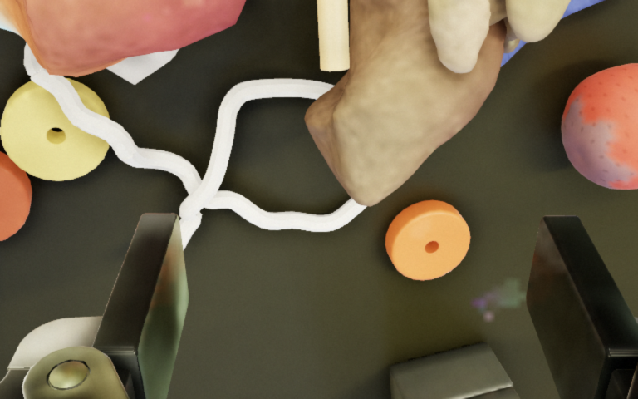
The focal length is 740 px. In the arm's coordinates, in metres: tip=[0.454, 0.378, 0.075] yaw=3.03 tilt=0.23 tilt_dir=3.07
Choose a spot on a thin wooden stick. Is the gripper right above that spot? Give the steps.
Thin wooden stick: pixel (338, 41)
Spot straight below the gripper: (253, 28)
Gap right in the picture ≈ 0.010 m
Gap up in the picture ≈ 0.021 m
Picture right, in the arm's axes = (cos(yaw), sin(yaw)) = (cos(3.03), sin(3.03)) = (-0.994, 0.111)
Picture up, in the arm's axes = (-sin(yaw), cos(yaw)) = (-0.111, -0.994)
Move = gap right × picture right + gap up × picture up = 0.010 × (-0.994, 0.111) + 0.021 × (-0.111, -0.994) = (-0.012, -0.020) m
Goal = tip + move = (0.454, 0.378) + (-0.012, -0.020) = (0.442, 0.358) m
Length of the move = √((-0.012)² + (-0.020)²) = 0.023 m
Lined up (within 0.02 m)? 0.023 ≥ 0.02, so no
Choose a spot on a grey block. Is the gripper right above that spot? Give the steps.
Grey block: pixel (487, 371)
Spot straight below the gripper: (253, 28)
Gap right in the picture ≈ 0.099 m
Gap up in the picture ≈ -0.166 m
Picture right, in the arm's axes = (cos(yaw), sin(yaw)) = (cos(3.03), sin(3.03)) = (-0.994, 0.111)
Picture up, in the arm's axes = (-sin(yaw), cos(yaw)) = (-0.111, -0.994)
Move = gap right × picture right + gap up × picture up = 0.099 × (-0.994, 0.111) + (-0.166) × (-0.111, -0.994) = (-0.080, 0.176) m
Goal = tip + move = (0.454, 0.378) + (-0.080, 0.176) = (0.374, 0.554) m
Length of the move = √((-0.080)² + 0.176²) = 0.193 m
Lined up (within 0.02 m)? 0.193 ≥ 0.02, so no
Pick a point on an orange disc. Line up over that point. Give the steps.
Orange disc: pixel (432, 249)
Spot straight below the gripper: (253, 28)
Gap right in the picture ≈ 0.071 m
Gap up in the picture ≈ -0.100 m
Picture right, in the arm's axes = (cos(yaw), sin(yaw)) = (cos(3.03), sin(3.03)) = (-0.994, 0.111)
Picture up, in the arm's axes = (-sin(yaw), cos(yaw)) = (-0.111, -0.994)
Move = gap right × picture right + gap up × picture up = 0.071 × (-0.994, 0.111) + (-0.100) × (-0.111, -0.994) = (-0.059, 0.107) m
Goal = tip + move = (0.454, 0.378) + (-0.059, 0.107) = (0.395, 0.485) m
Length of the move = √((-0.059)² + 0.107²) = 0.122 m
Already lined up (within 0.02 m)? 0.122 ≥ 0.02, so no
